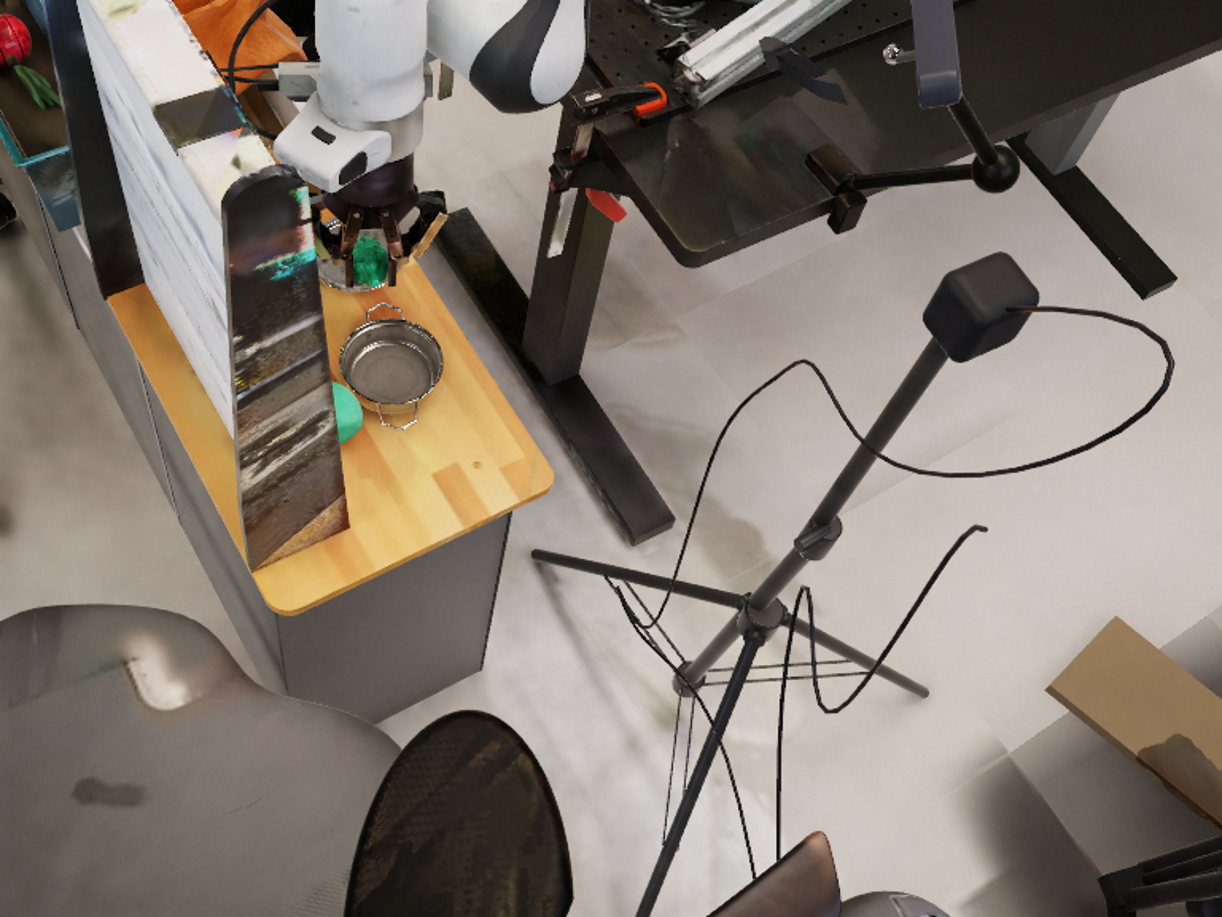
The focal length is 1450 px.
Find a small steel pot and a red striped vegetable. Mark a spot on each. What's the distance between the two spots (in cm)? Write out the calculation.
Small steel pot: at (376, 378), depth ~ 142.4 cm
Red striped vegetable: at (10, 27), depth ~ 136.7 cm
Offset in the image plane ~ 46.9 cm
Depth offset = 142.4 - 136.7 = 5.7 cm
Distance = sqrt(offset in the image plane**2 + depth offset**2) = sqrt(46.9**2 + 5.7**2) = 47.2 cm
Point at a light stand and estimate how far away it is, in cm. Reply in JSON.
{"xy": [965, 300], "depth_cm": 99.0}
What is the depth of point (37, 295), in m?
2.082
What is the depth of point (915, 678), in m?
1.984
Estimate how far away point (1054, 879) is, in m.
1.873
